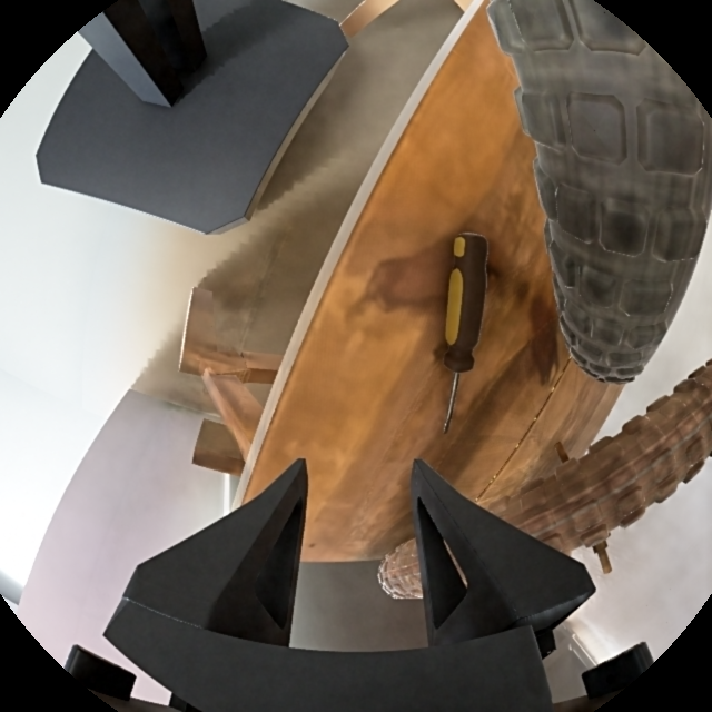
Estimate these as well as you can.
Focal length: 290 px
**Question:** What is the Euclidean distance between the point at (531, 511) and the point at (359, 205)?
[A] 17.8 centimetres [B] 36.8 centimetres [C] 8.6 centimetres [D] 76.2 centimetres
**Answer:** [A] 17.8 centimetres

**Question:** Relative to the camera, is the point at (498, 168) farther off than the point at (414, 127)?
[A] No [B] Yes
**Answer:** [B] Yes

**Question:** What's the depth to the point at (359, 205)?
[A] 37.2 centimetres [B] 14.4 centimetres [C] 23.1 centimetres
**Answer:** [B] 14.4 centimetres

**Question:** Depth-wise, the point at (394, 389) or the point at (531, 511): which comes first?
[A] the point at (531, 511) [B] the point at (394, 389)
**Answer:** [A] the point at (531, 511)

**Question:** Estimate how far from the lens the point at (504, 273) is.
[A] 17.8 centimetres [B] 33.7 centimetres [C] 63.8 centimetres
**Answer:** [A] 17.8 centimetres

